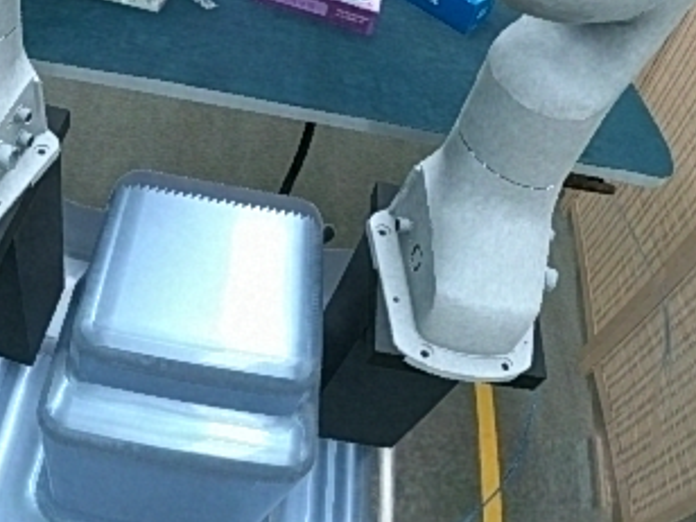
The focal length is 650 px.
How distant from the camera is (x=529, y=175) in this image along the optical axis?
510mm

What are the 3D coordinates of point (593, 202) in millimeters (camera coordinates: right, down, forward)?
(720, -138, 1809)

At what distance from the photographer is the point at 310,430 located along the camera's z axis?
56.6cm

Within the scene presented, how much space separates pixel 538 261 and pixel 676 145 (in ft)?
3.646

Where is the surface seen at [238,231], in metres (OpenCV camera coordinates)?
(-0.097, -0.026, 0.569)

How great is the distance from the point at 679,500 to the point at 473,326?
1.002m

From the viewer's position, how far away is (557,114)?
464 mm

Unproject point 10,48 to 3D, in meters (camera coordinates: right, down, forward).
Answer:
(-0.280, -0.174, 0.465)

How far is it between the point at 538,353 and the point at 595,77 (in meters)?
0.258

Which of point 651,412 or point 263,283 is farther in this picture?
point 651,412

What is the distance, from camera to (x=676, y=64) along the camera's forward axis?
147.0 centimetres

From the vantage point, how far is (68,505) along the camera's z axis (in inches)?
26.29

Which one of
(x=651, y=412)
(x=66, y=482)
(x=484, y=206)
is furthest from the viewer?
(x=651, y=412)

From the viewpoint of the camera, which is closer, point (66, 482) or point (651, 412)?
point (66, 482)

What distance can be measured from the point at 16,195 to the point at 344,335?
384 mm

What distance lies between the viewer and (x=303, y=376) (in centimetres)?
51.6

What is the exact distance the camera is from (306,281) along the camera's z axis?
1.840 feet

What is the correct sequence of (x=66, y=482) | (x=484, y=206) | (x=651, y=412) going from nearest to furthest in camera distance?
(x=484, y=206)
(x=66, y=482)
(x=651, y=412)

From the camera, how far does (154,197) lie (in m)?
0.562

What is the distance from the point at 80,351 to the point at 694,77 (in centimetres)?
146.9

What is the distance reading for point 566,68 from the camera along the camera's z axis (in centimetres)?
46.1

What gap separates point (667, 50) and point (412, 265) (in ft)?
4.362
